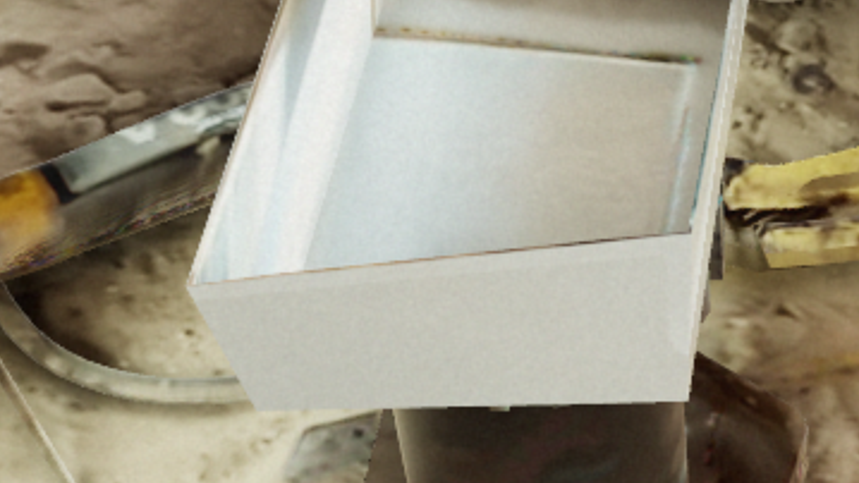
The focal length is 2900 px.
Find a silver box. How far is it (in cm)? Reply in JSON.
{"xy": [577, 92], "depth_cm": 79.9}
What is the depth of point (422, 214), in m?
0.770
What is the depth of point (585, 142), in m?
0.788
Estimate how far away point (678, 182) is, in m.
0.781
